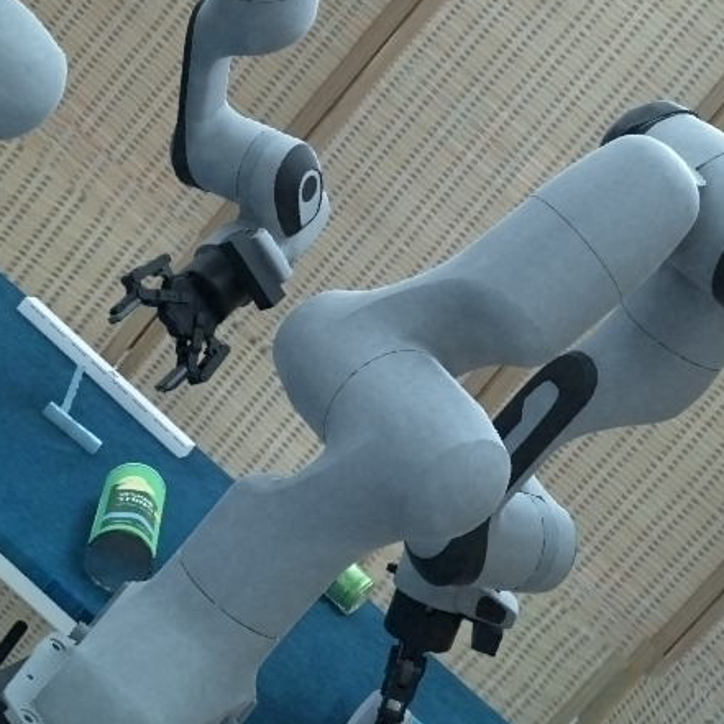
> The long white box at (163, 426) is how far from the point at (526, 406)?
76 centimetres.
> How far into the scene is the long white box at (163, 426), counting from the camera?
202 centimetres.
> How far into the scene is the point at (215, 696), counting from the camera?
117 centimetres.
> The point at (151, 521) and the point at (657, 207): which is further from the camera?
The point at (151, 521).
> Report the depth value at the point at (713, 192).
122 centimetres.
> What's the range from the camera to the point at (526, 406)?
138 centimetres.
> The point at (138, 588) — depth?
122 centimetres.
